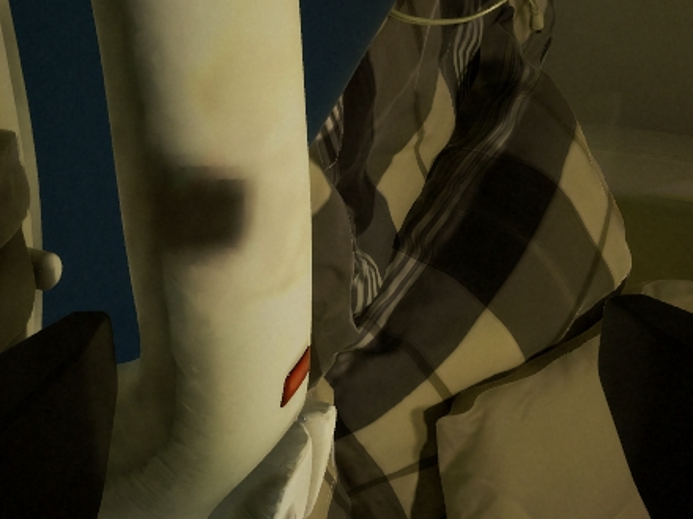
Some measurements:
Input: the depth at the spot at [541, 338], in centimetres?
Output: 80.7
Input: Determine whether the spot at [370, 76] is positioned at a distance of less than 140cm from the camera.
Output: yes
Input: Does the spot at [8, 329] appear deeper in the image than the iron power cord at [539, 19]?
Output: no
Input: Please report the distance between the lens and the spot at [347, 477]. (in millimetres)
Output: 772
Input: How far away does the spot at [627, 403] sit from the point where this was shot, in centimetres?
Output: 10.3
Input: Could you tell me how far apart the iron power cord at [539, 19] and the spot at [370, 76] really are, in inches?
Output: 17.9
